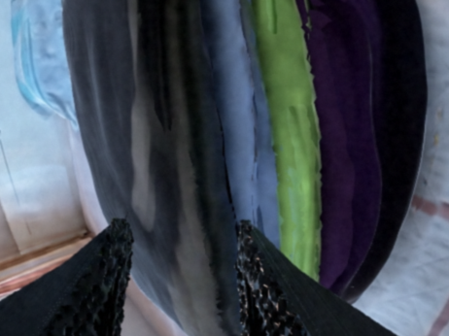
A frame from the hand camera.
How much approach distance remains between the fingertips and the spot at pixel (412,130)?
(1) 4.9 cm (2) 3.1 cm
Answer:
(1)
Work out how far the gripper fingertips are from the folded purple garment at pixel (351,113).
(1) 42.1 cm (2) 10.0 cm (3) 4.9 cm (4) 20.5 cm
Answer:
(2)
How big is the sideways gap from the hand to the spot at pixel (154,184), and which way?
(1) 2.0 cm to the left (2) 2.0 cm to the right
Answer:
(1)
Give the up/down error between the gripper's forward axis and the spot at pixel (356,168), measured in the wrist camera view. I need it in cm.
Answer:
0.2 cm up
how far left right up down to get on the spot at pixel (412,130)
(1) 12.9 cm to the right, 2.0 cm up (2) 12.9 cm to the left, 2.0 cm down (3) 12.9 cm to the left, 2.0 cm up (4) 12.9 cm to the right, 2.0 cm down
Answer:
(1)
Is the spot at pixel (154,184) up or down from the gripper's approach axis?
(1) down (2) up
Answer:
(1)
